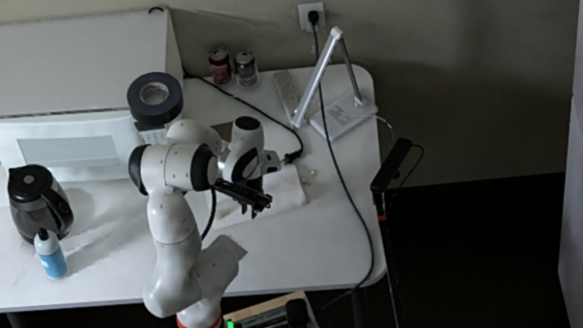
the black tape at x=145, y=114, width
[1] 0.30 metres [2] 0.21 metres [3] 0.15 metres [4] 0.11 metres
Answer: 3
